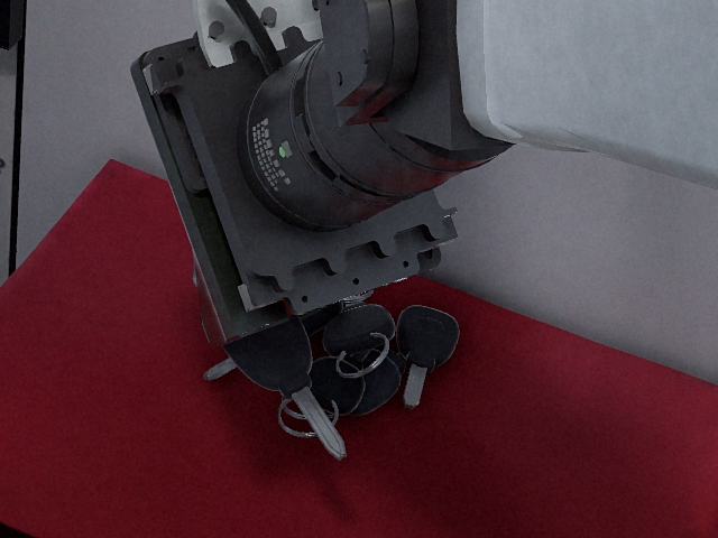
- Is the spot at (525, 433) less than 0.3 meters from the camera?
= Nope
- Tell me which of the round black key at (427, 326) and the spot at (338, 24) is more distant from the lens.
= round black key at (427, 326)
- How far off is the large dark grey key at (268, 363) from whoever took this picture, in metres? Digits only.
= 0.767
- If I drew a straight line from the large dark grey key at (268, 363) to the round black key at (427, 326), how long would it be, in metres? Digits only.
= 0.126
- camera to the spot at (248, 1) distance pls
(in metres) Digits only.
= 0.694
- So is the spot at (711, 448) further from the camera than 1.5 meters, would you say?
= Nope
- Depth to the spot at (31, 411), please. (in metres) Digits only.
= 0.823
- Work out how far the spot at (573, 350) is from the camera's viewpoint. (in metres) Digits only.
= 0.889
